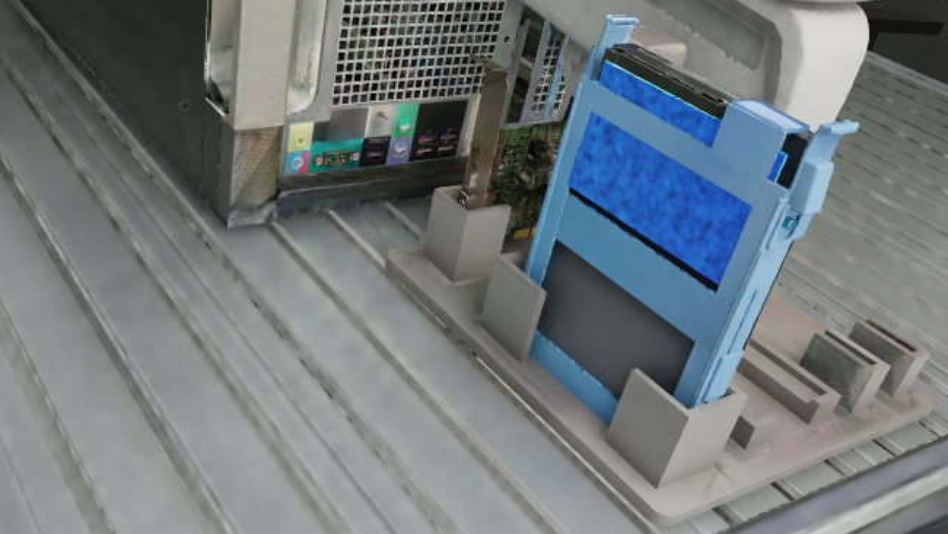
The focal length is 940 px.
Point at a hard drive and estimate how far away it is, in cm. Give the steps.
Pixel: (665, 245)
Opposite edges: (577, 398), (725, 87)
Span in the image = sqrt((725 - 577)^2 + (398 - 87)^2) = 344 px
Physical span ≈ 14.8 cm
Depth = focal length * physical span / span in the image = 940 * 14.8 / 344 = 40.4 cm
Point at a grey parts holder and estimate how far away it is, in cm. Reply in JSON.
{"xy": [668, 470], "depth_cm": 39.2}
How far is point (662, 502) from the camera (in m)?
0.39
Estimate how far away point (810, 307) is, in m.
0.56
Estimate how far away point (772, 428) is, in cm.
43.1
